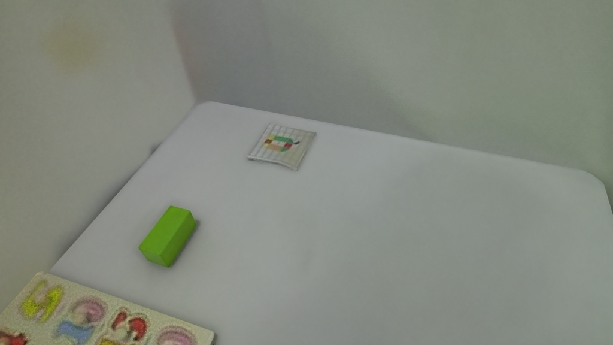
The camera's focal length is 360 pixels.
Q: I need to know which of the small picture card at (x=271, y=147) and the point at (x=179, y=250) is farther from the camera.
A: the small picture card at (x=271, y=147)
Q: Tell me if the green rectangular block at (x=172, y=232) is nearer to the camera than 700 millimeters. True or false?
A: true
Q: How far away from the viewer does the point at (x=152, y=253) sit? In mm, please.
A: 389 millimeters
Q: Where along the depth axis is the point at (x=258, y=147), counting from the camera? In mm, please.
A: 534 millimeters
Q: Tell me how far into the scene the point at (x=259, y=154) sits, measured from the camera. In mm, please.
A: 524 millimeters
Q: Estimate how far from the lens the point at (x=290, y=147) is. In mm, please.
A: 534 millimeters
